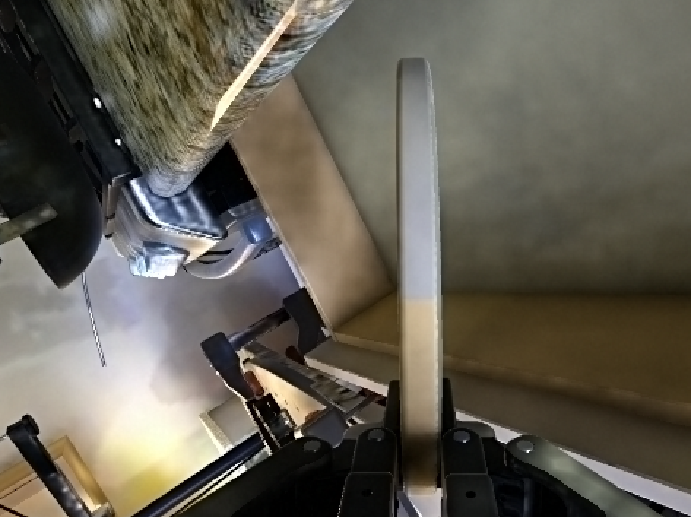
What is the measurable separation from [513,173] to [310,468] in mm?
232

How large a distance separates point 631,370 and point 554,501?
0.341ft

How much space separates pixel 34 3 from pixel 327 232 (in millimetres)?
317

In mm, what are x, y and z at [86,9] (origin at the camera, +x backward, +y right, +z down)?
(-363, -167, -166)

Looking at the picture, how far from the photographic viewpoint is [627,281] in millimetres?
274

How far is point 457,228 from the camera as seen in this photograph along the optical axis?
15.36 inches

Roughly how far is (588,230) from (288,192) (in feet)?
0.954

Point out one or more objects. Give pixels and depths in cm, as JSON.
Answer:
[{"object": "stove knob", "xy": [161, 265], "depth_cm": 61.9}, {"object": "dark pan", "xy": [22, 167], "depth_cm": 44.8}]

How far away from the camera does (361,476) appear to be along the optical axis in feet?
0.429

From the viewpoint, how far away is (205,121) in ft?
0.897

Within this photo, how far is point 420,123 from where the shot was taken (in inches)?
5.87

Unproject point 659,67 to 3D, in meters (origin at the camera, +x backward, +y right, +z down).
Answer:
(-0.205, 0.139, -0.085)

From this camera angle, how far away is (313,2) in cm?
15.0

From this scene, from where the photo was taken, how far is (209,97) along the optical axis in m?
0.241

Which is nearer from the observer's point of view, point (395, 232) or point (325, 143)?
point (395, 232)

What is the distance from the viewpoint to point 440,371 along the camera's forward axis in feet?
0.460

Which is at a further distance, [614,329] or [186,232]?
[186,232]

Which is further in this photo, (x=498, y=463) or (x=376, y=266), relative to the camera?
(x=376, y=266)
